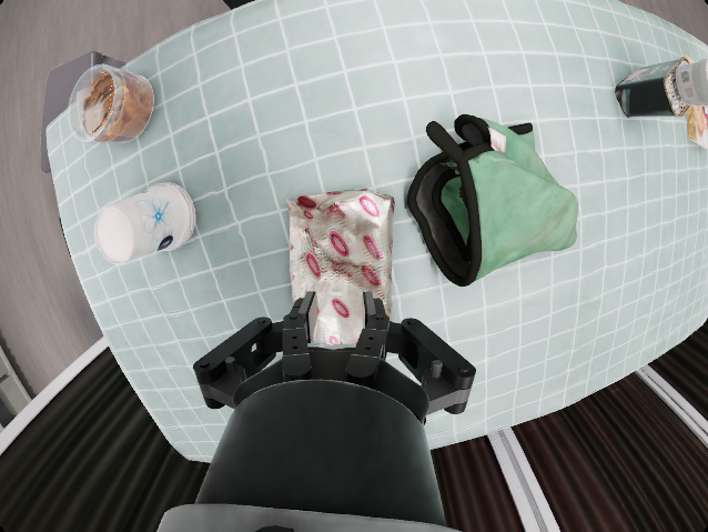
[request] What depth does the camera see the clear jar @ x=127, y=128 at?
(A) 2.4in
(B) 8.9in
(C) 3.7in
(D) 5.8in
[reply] B
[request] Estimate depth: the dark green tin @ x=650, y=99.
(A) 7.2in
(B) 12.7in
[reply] A
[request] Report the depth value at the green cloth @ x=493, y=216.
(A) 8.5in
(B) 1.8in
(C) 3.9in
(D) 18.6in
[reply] A
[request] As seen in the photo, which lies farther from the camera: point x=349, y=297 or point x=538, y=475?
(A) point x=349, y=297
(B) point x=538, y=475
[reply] B
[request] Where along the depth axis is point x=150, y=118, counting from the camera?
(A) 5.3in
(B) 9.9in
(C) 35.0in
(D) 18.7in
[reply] B
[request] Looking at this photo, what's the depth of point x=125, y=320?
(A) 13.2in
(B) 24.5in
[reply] A
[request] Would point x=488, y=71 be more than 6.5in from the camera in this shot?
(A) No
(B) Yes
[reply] B
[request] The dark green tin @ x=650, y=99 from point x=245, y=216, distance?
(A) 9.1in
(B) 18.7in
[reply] B
